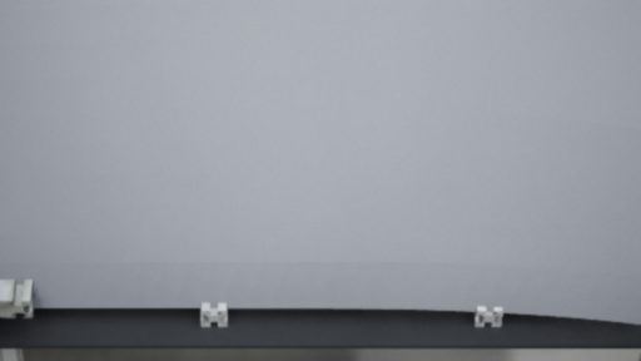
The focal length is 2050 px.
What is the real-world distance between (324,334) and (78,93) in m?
0.441

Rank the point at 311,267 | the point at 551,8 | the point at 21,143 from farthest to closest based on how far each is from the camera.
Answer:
1. the point at 311,267
2. the point at 21,143
3. the point at 551,8

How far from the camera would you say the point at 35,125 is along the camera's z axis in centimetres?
209.0

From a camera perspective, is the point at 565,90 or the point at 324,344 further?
the point at 324,344

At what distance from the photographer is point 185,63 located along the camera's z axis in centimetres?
204.0

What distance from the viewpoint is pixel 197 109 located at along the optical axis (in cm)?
208.6

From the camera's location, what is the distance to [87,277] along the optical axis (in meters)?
2.265

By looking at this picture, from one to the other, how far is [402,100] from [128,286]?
0.407m

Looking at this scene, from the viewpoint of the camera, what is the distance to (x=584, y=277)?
2257 millimetres

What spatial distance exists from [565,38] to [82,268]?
60.8 centimetres

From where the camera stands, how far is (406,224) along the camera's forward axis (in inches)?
87.07

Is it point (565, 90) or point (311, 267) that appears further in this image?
point (311, 267)

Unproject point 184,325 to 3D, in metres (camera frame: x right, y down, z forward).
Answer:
(-0.154, 0.163, 2.318)

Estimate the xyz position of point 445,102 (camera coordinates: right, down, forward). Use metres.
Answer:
(0.126, -0.079, 2.079)

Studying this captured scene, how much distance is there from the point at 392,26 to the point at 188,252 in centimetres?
38.7

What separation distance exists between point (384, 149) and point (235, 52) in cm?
20.4

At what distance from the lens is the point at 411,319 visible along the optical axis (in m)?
2.332

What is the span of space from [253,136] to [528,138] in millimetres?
283

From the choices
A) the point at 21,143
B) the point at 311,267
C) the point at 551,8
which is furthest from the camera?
the point at 311,267

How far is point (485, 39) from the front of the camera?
79.32 inches

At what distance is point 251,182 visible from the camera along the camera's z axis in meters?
2.163

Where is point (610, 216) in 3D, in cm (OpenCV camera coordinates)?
(30.8, 3.8, 217.7)

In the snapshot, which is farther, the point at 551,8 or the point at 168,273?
the point at 168,273
